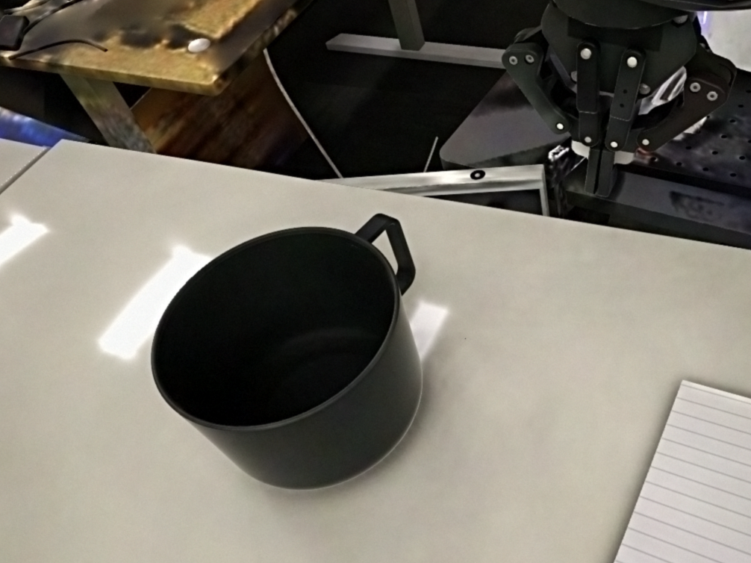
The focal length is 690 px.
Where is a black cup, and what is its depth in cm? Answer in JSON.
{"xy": [296, 353], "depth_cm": 43.0}
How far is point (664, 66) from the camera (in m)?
0.363
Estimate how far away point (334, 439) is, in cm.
32.3
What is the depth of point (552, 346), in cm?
40.3
